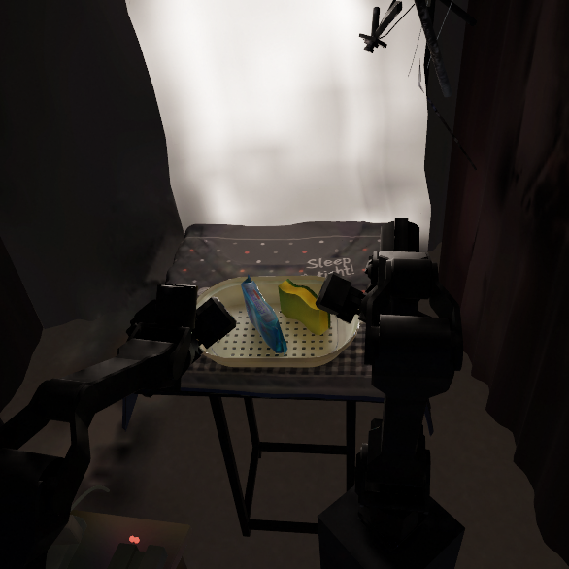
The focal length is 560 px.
Operator: What is the depth value of the yellow sponge near <303, 305>?
A. 60.2 cm B. 36.1 cm C. 100.3 cm D. 21.6 cm
Robot: C
Operator: how far away is the blue package near <273, 336> from the spot at <435, 287>
A. 48.3 cm B. 76.7 cm C. 121.9 cm
Robot: A
Operator: Distance of the spot at <364, 258> from the lens?
A. 198.3 cm B. 120.0 cm
Robot: B
